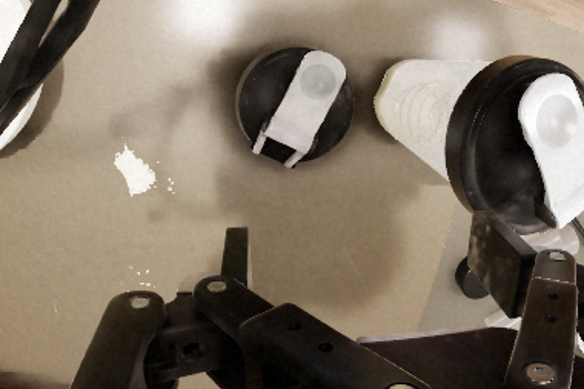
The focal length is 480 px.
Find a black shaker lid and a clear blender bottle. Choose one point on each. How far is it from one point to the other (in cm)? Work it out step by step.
Black shaker lid: at (295, 105), depth ~ 34.2 cm
Clear blender bottle: at (409, 96), depth ~ 31.3 cm
Offset across the image ~ 7.7 cm
Depth offset = 34.2 - 31.3 = 2.9 cm
Straight-line distance = sqrt(offset across the image**2 + depth offset**2) = sqrt(7.7**2 + 2.9**2) = 8.2 cm
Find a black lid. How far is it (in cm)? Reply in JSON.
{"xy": [534, 168], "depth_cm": 19.9}
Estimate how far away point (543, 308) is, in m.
0.083
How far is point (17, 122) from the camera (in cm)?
31.2
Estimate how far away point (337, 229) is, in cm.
42.7
